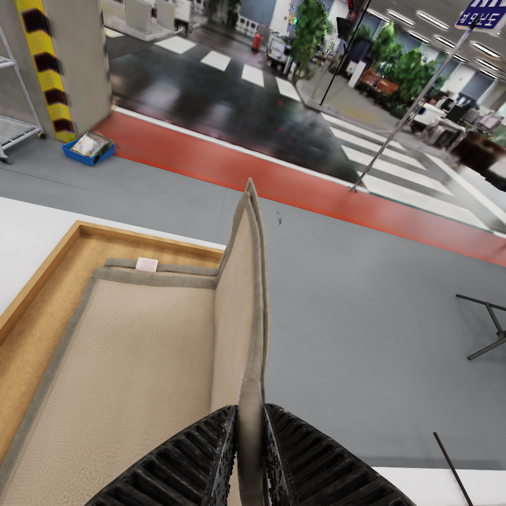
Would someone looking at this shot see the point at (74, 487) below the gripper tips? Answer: yes
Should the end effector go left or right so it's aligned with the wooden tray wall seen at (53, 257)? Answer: left
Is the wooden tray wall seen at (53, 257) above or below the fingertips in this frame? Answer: above
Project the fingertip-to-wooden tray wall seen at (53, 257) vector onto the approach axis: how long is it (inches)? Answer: approximately 8.1 inches
